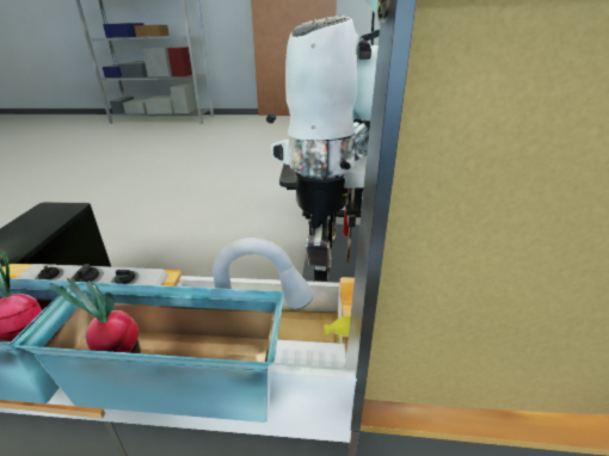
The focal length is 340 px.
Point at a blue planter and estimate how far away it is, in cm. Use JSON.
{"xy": [222, 373], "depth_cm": 33.6}
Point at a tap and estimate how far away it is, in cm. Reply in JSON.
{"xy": [285, 270], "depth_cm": 41.0}
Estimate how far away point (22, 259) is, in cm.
98.5
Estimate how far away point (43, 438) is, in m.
0.520
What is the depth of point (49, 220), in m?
1.181
